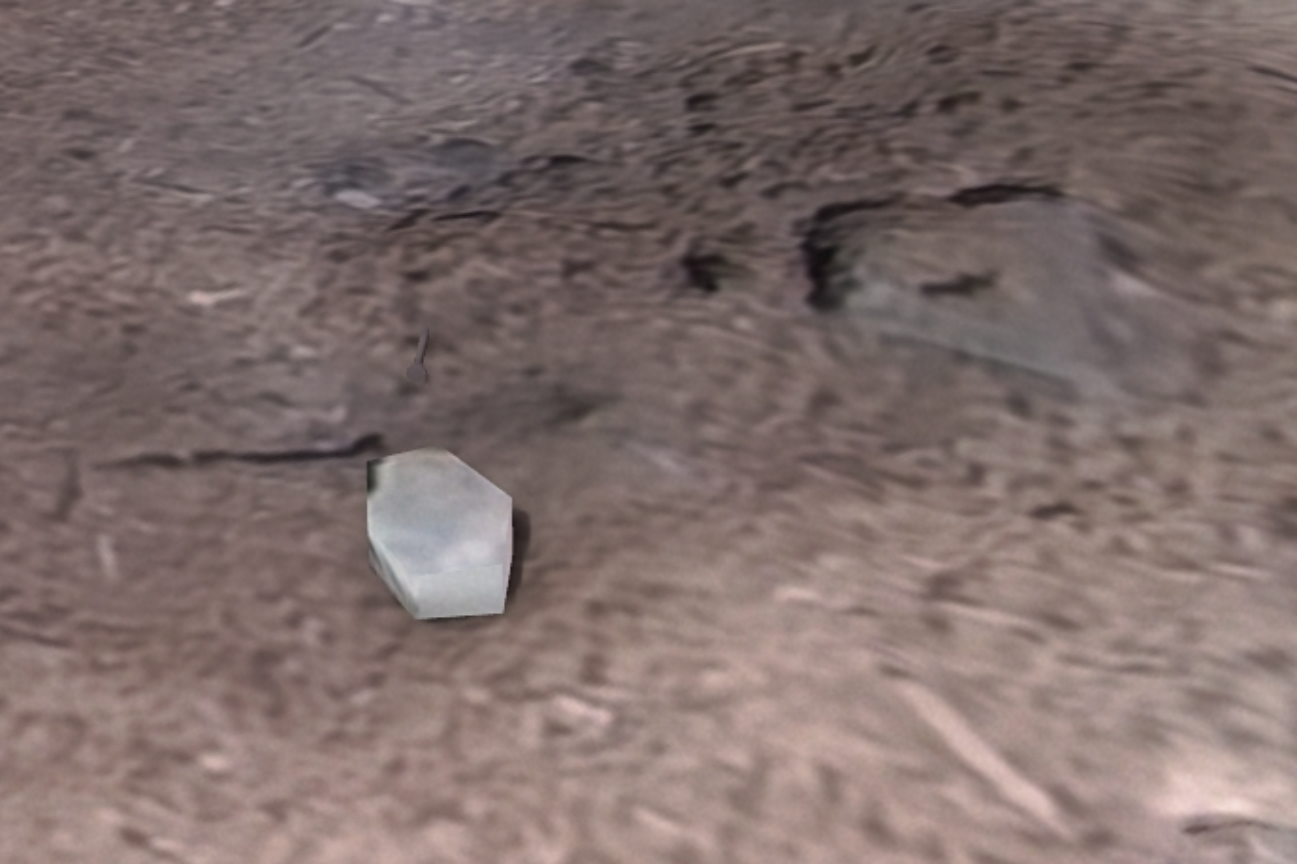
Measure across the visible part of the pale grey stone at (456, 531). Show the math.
Real span ≈ 3.3 cm
Edges: (369, 531), (512, 531)
Apparent span = 512 - 369 = 143 px
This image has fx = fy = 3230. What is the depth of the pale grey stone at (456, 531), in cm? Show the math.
Distance = focal length · real span / apparent span = 3230 · 3.3 / 143 = 74.5 cm
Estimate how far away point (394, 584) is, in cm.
73.1
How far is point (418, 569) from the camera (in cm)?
72.1
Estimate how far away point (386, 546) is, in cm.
72.8
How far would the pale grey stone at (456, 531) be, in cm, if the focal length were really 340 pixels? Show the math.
Distance = focal length · real span / apparent span = 340 · 3.3 / 143 = 7.8 cm
